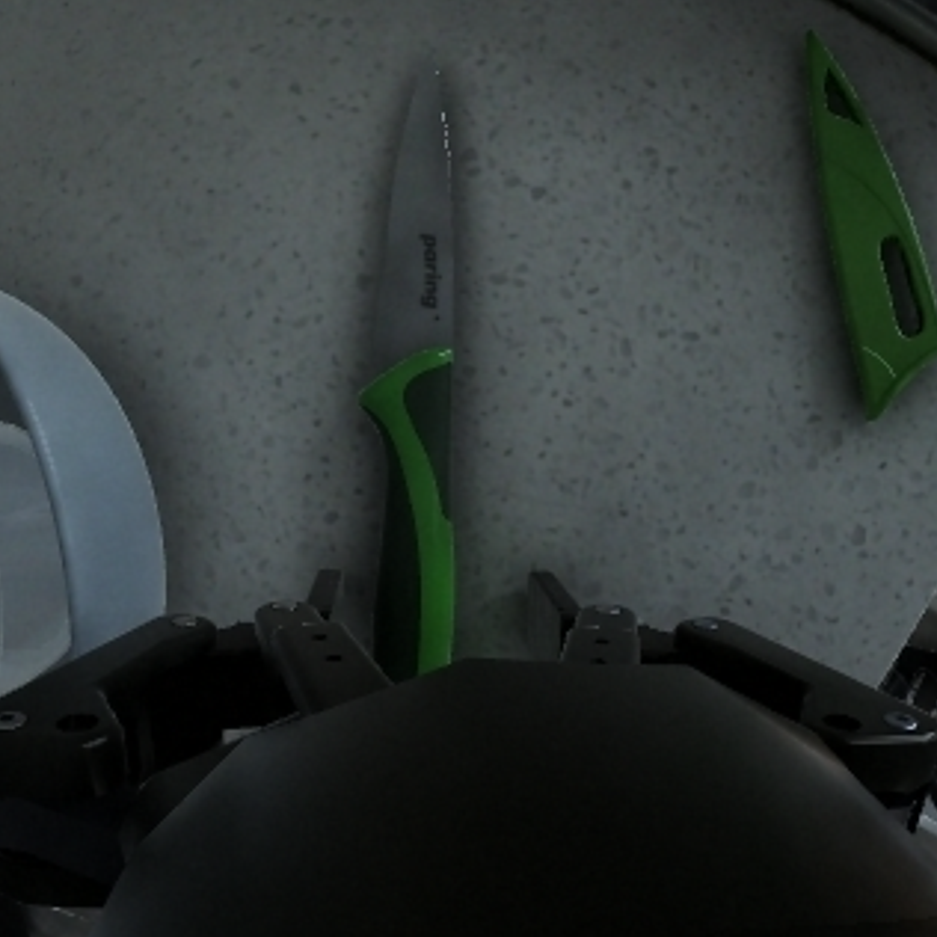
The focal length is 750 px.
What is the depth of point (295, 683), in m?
0.097
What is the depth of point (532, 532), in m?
0.185
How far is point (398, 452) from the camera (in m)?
0.179
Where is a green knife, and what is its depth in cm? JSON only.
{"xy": [410, 321], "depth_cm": 18.1}
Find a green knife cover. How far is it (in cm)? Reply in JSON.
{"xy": [876, 217], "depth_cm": 15.1}
